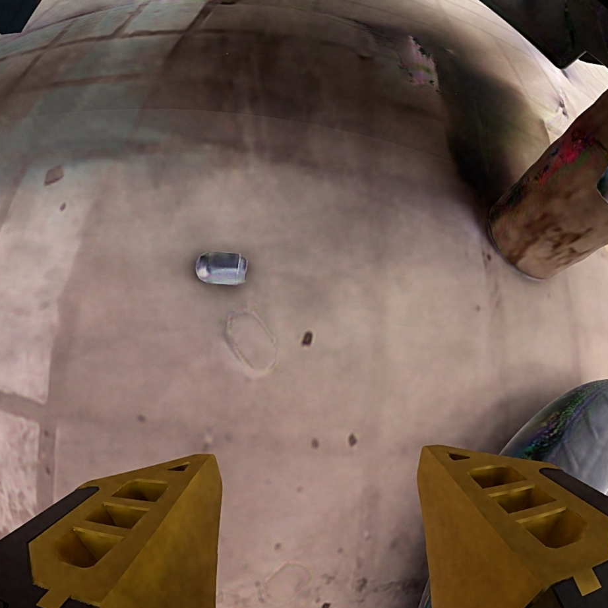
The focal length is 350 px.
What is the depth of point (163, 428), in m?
0.183
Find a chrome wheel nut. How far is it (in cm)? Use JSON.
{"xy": [209, 267], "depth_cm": 19.0}
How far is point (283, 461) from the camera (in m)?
0.191
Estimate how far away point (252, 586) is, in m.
0.169
